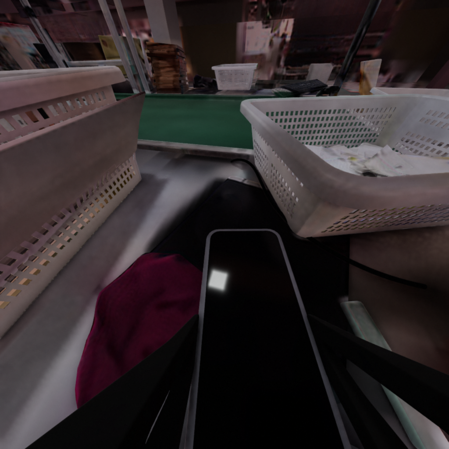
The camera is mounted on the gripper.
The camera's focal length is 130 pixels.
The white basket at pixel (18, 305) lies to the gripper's left.
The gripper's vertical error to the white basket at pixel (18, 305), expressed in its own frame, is 16 mm down.
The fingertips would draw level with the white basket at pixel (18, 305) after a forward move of 38 mm.
